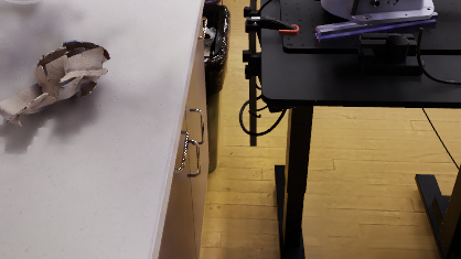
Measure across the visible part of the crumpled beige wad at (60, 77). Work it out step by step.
Physical span ≈ 18.6 cm
Opposite edges: (1, 115), (106, 49)
Span in the image = √((106 - 1)² + (115 - 49)²) = 124 px
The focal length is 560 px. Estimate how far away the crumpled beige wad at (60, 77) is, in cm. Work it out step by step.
Depth = focal length · physical span / span in the image = 560 · 18.6 / 124 = 84.0 cm
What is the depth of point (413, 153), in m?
2.012
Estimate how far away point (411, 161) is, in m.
1.980
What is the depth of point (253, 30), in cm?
112.2
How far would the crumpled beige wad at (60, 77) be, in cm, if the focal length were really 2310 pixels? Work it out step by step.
Depth = focal length · physical span / span in the image = 2310 · 18.6 / 124 = 346.5 cm
